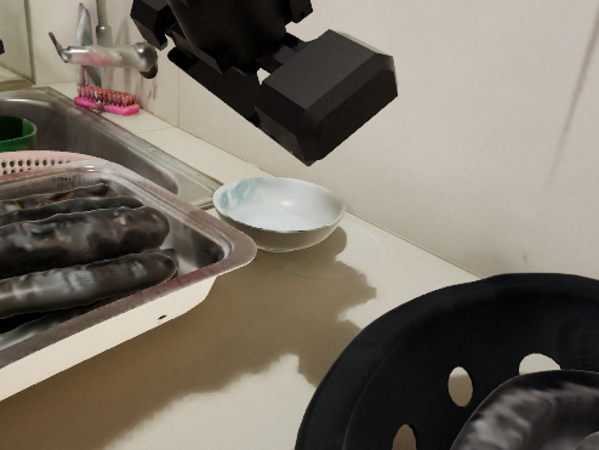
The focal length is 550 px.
What is the depth value of the chrome tap at pixel x=141, y=56? (in inches) Round it. Return JSON.
Answer:
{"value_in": 34}
What is the depth value of the surface at x=155, y=165? (in inches) Round it. Return JSON.
Answer:
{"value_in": 29}
What is the depth value of the surface at x=481, y=429? (in inches) Round it. Return JSON.
Answer:
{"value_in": 11}
What is the depth value of the white bowl at pixel x=238, y=205? (in inches) Round it. Return JSON.
Answer:
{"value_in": 24}
What is the depth value of the surface at x=90, y=62? (in inches) Round it. Return JSON.
Answer:
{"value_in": 32}
What is the depth value of the dark eggplant at pixel x=44, y=284? (in inches) Round it. Return JSON.
Answer:
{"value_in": 14}
